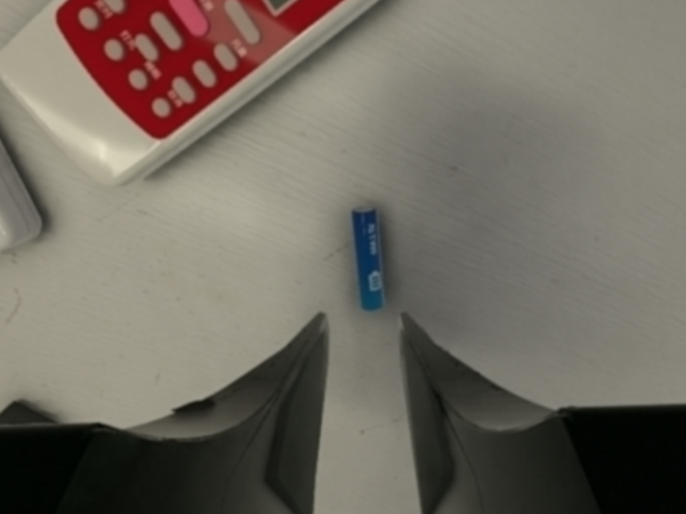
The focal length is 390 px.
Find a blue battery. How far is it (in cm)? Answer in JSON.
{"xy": [361, 239], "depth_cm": 15.1}
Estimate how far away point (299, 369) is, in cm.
9.3
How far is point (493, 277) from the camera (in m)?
0.169
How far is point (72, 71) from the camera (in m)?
0.120
